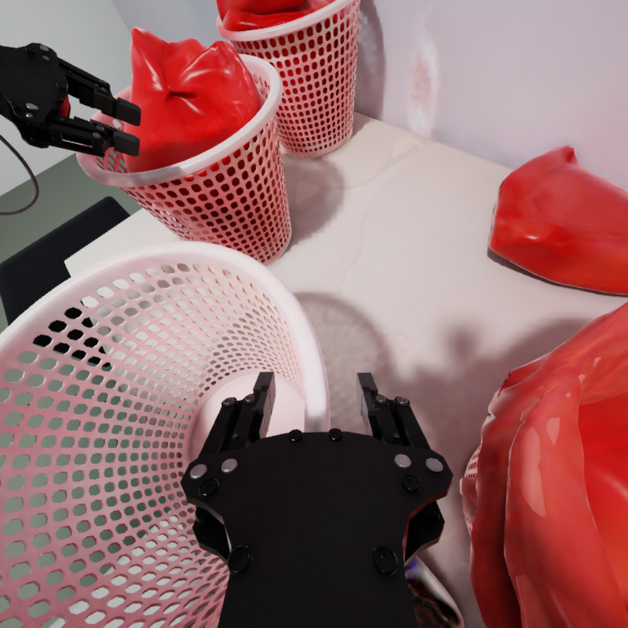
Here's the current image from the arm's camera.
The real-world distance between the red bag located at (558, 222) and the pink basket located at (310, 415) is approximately 44.7 cm.
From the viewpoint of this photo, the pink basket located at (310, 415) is 15.7 cm away.
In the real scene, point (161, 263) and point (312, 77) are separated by 51.8 cm, point to point.
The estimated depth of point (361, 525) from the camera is 7.5 cm.
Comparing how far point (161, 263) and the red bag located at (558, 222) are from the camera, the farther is the red bag located at (558, 222).
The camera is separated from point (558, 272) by 40.3 cm.
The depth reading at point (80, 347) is 27.2 cm.
